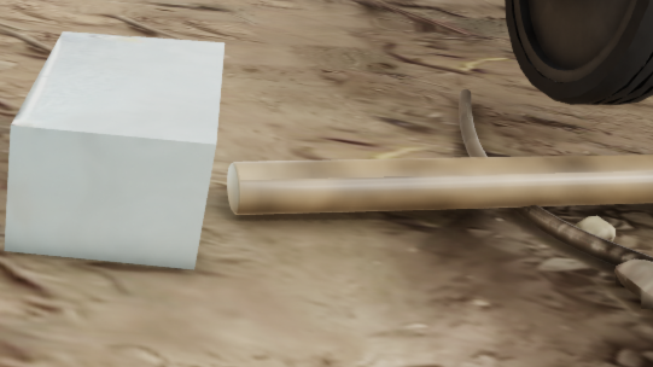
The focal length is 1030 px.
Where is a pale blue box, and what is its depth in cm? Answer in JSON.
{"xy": [82, 151], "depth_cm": 40.5}
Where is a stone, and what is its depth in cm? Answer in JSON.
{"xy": [648, 277], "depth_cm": 42.7}
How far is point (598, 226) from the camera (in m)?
0.482
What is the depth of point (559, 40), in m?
0.618
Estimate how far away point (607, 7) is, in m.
0.569
